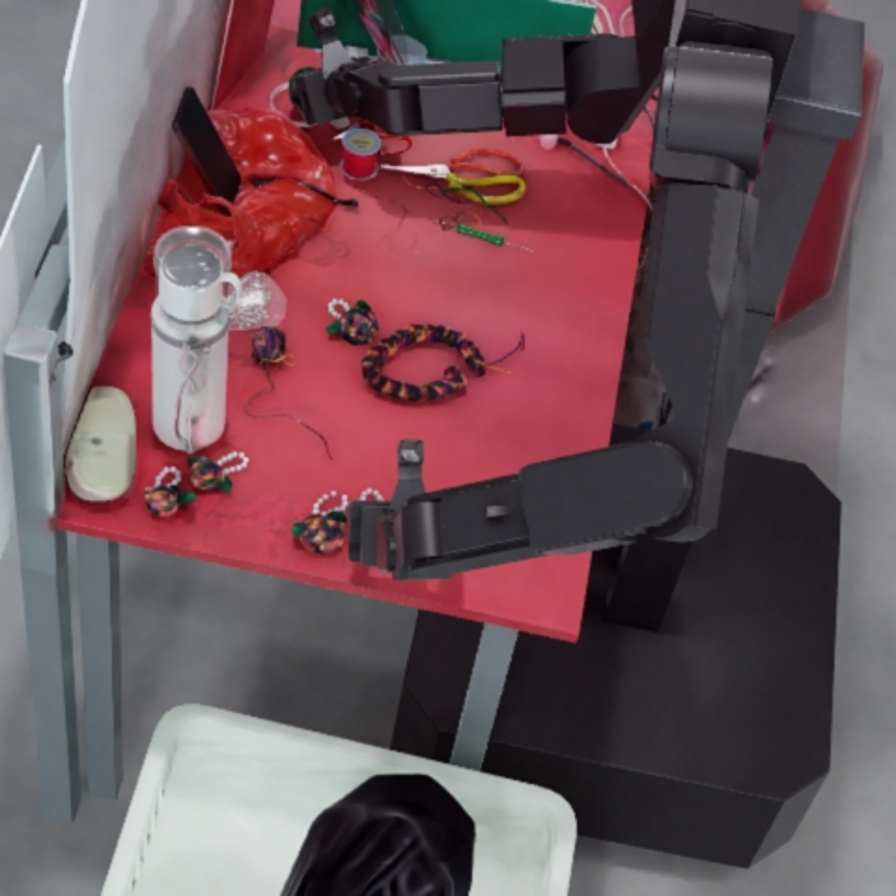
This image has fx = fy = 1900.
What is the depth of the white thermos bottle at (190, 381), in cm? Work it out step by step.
True size ≈ 14.5 cm
Edges: (190, 321), (190, 453)
Size in pixels = 453 − 321 = 132 px
Depth = focal length × true size / size in pixels = 1900 × 14.5 / 132 = 208.7 cm
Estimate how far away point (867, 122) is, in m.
3.646
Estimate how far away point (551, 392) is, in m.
2.368
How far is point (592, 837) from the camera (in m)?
2.748
